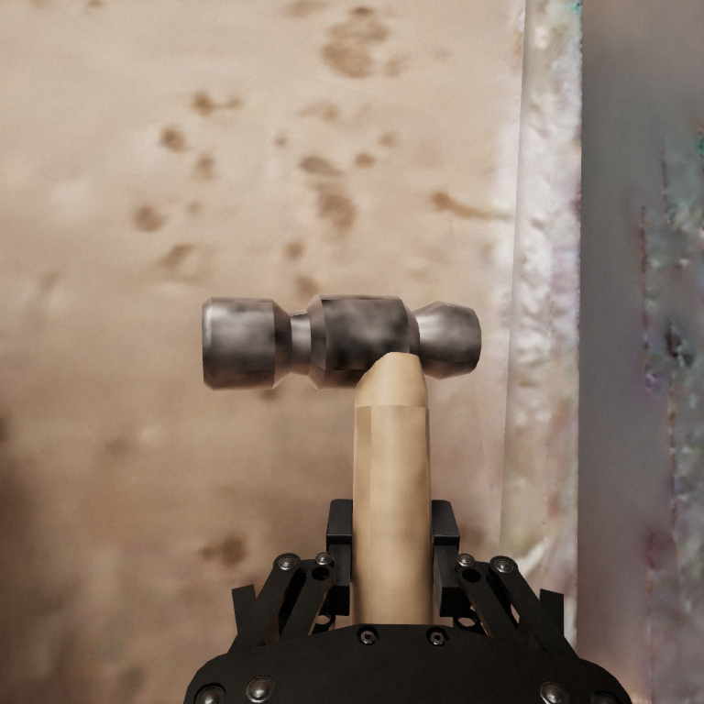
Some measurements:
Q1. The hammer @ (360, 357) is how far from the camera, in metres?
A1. 0.168

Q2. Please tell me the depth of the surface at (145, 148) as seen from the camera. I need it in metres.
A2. 0.228

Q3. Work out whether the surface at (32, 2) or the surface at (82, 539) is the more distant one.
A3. surface at (32, 2)

